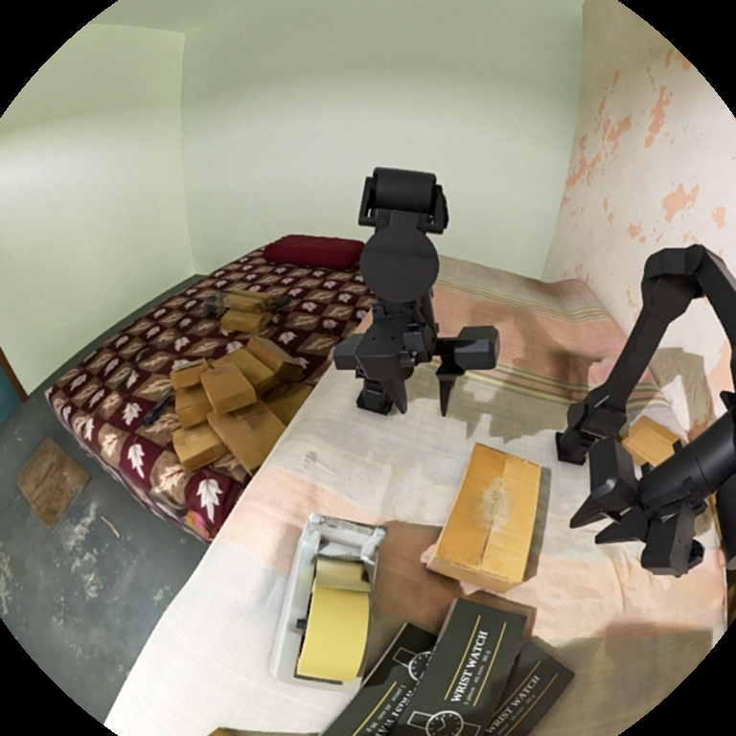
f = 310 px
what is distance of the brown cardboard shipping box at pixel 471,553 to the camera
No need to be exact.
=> 31 cm
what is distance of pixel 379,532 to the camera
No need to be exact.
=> 29 cm
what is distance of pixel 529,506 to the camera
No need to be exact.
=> 36 cm
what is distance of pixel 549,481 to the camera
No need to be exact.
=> 45 cm
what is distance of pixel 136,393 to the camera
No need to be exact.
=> 85 cm
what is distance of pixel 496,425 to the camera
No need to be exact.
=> 56 cm
